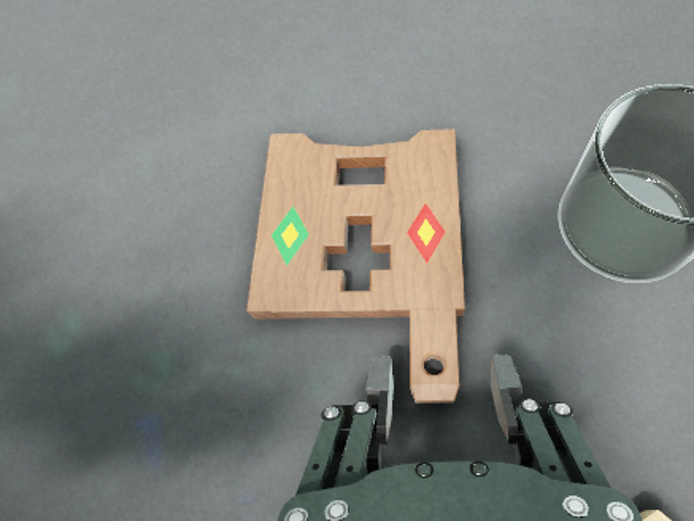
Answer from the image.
The distance from the camera to the end board at (296, 256) is 9 inches.
The surface at (202, 138) lies at roughly 11 inches from the camera.
The surface at (202, 453) is at a depth of 8 inches.
As far as I can tell, the surface at (337, 488) is 5 inches from the camera.
The distance from the end board at (296, 256) to the surface at (373, 56) is 6 inches.
Comparing how far the surface at (373, 56) and the surface at (315, 434) are from the camera, the farther is the surface at (373, 56).
The z-distance from the camera to the surface at (569, 278) is 8 inches.
